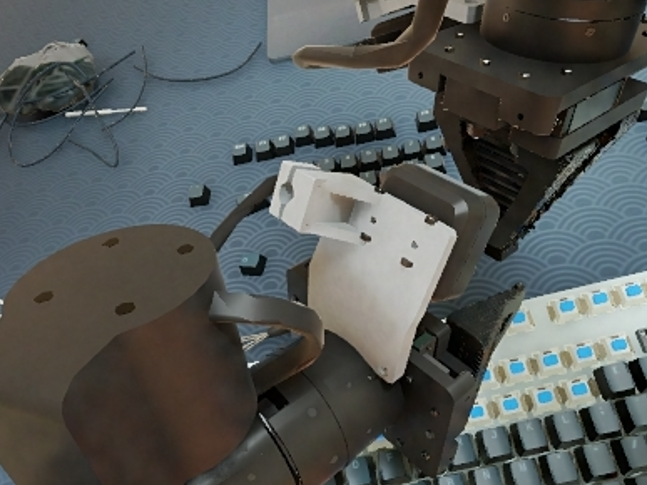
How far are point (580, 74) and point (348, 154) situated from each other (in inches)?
11.18

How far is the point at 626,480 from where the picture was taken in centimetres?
25.2

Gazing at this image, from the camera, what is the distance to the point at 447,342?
21.9cm

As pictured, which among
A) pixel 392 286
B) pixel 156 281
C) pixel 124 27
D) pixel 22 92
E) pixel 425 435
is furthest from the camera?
pixel 124 27

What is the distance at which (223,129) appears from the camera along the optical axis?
533 millimetres

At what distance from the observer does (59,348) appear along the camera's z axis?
0.123 m

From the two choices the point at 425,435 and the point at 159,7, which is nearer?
the point at 425,435

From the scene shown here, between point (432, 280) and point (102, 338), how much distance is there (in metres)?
0.102

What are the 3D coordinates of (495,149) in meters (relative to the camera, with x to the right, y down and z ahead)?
(0.077, -0.040, 0.238)

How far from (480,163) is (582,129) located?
6.0 cm

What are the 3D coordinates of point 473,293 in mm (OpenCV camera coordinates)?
(105, 36, 363)

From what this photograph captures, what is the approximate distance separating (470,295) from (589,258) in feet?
0.278

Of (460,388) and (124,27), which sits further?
(124,27)

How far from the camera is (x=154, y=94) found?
59.5cm

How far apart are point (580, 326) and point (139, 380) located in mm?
257

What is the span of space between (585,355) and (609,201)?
149 mm

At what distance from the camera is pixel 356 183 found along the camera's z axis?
0.192 m

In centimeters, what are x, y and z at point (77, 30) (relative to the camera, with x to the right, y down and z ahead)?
(-30.8, -26.3, 71.7)

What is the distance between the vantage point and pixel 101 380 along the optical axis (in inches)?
4.77

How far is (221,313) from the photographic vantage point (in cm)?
14.2

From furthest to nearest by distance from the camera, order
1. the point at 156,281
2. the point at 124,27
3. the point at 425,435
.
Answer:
the point at 124,27 → the point at 425,435 → the point at 156,281

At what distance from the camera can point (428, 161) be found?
1.423 ft
